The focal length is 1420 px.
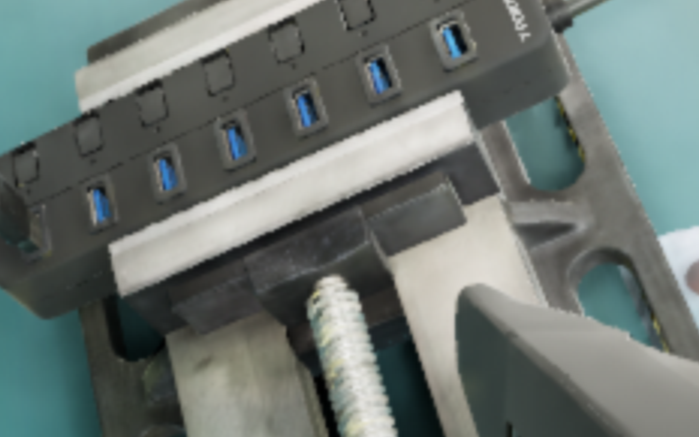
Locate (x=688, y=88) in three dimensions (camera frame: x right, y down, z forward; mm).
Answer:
(94, -36, 406)

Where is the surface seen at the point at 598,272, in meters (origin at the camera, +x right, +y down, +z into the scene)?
(0.067, 0.015, 0.389)

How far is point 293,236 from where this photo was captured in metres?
0.36

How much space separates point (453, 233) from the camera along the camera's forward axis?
0.37 m

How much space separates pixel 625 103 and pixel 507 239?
0.07m

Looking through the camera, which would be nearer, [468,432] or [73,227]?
[468,432]

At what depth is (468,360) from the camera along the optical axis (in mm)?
165

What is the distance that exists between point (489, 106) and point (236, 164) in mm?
67

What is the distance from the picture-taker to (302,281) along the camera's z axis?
14.26 inches

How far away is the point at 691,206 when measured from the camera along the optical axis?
0.39m

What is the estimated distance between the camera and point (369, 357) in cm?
35.1

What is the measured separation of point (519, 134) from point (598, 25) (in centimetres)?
4.1

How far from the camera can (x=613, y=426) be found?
112 millimetres

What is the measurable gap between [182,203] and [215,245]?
1.7cm

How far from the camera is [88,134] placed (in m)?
0.40
